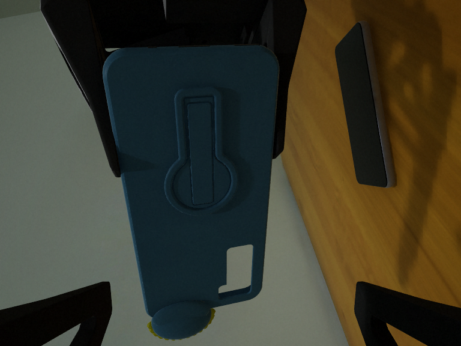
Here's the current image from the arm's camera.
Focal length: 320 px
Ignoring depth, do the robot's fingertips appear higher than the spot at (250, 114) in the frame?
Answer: No
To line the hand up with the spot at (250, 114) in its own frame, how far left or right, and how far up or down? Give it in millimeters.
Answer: Right: 9 millimeters, then up: 72 millimeters
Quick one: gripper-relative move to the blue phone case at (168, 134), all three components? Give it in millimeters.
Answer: Left: 30 millimeters, then up: 63 millimeters, then forward: 32 millimeters
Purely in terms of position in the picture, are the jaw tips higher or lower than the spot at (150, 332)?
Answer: Higher
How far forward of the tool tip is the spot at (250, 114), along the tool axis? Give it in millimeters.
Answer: 40 millimeters
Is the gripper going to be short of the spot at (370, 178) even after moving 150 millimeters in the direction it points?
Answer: Yes
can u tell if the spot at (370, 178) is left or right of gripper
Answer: Right
